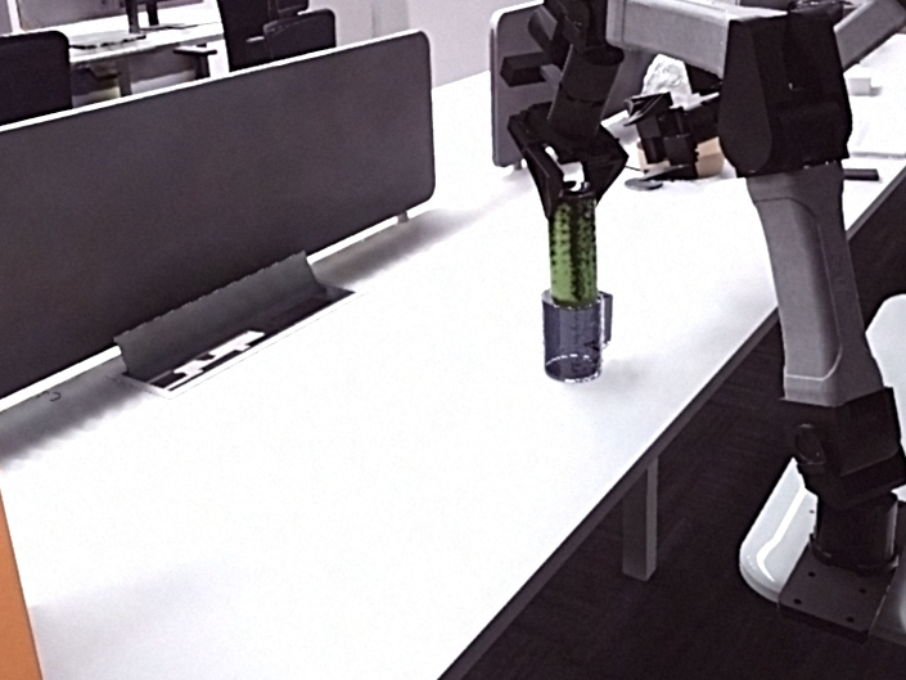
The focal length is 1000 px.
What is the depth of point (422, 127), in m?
1.838
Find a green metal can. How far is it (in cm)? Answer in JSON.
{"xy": [566, 243], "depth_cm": 115.2}
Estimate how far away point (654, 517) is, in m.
1.965
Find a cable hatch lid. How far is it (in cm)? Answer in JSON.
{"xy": [210, 318], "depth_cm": 140.7}
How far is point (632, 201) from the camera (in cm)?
187.1
